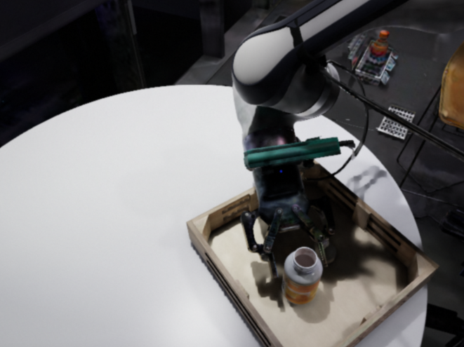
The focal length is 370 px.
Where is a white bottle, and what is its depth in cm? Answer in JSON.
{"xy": [295, 267], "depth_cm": 51.9}
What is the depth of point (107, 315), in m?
0.555
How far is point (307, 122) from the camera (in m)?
0.900
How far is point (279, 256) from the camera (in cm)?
62.9
